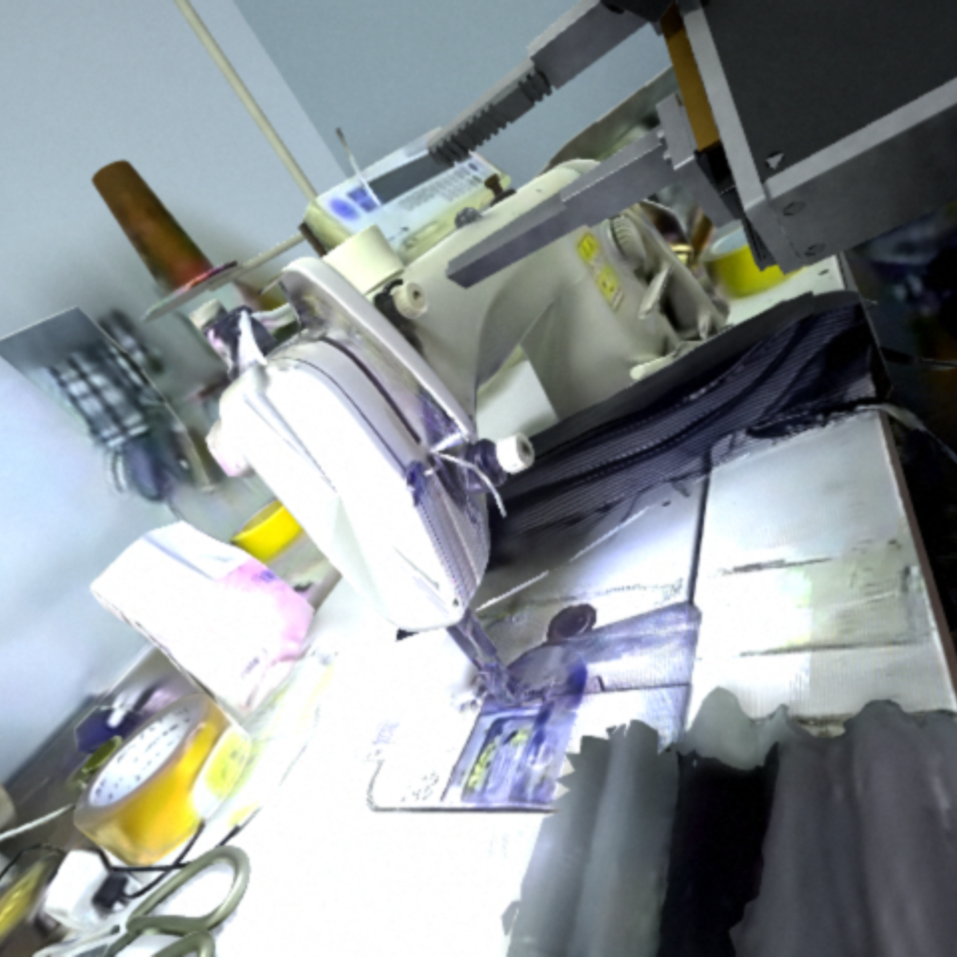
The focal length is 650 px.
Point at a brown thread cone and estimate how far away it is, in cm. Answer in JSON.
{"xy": [184, 258], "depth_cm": 64.3}
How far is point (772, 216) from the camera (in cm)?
17.1
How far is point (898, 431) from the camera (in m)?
0.900
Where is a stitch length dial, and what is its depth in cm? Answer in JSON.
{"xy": [619, 230], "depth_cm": 55.5}
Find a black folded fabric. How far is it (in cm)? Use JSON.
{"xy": [686, 371], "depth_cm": 46.8}
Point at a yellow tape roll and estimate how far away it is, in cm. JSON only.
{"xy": [192, 738], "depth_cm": 44.7}
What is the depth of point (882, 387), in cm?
40.6
